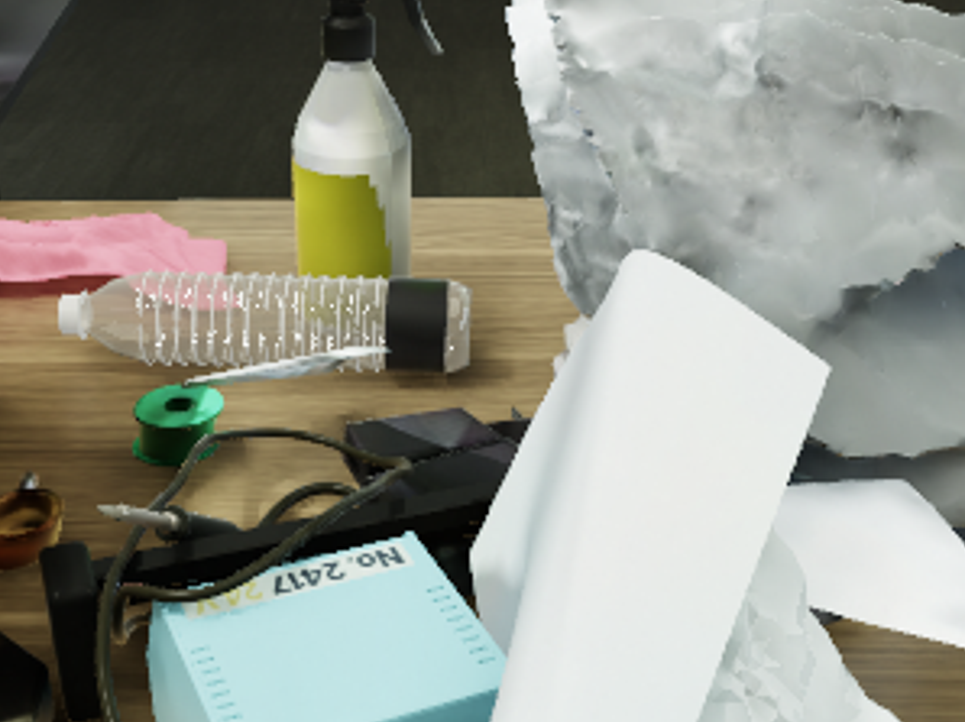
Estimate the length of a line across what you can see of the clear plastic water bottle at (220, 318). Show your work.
Real size ≈ 26.4 cm
Endpoints: (58, 313), (468, 327)
Size in the image = √((468 − 58)² + (327 − 313)²) = 410 px
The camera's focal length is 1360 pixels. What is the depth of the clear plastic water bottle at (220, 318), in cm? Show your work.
Distance from the camera = focal length × real size / size in the image = 1360 × 26.4 / 410 = 87.6 cm
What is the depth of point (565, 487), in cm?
50.6
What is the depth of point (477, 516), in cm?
63.5
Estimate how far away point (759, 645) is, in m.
0.464
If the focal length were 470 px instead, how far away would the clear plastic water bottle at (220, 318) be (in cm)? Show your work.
Distance from the camera = focal length × real size / size in the image = 470 × 26.4 / 410 = 30.3 cm
